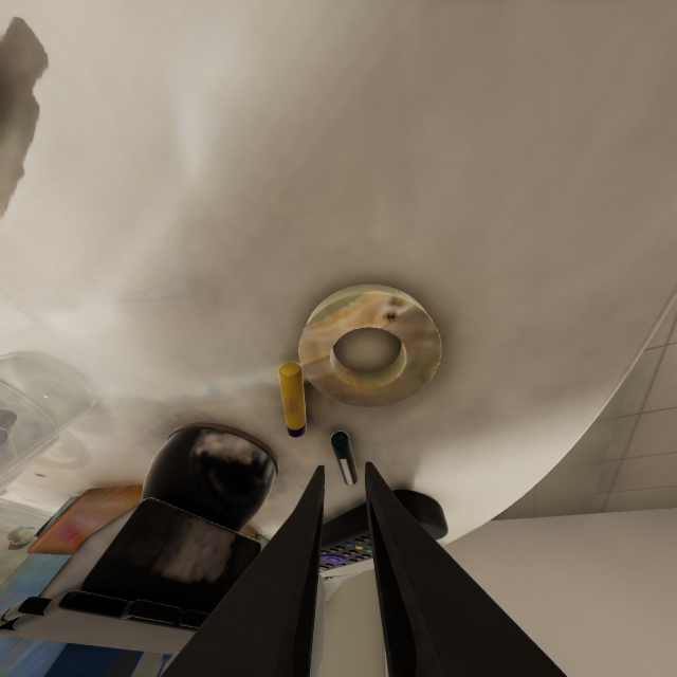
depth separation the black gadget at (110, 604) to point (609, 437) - 108 cm
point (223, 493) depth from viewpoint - 10 cm
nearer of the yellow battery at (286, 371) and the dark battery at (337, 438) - the yellow battery
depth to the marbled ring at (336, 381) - 8 cm
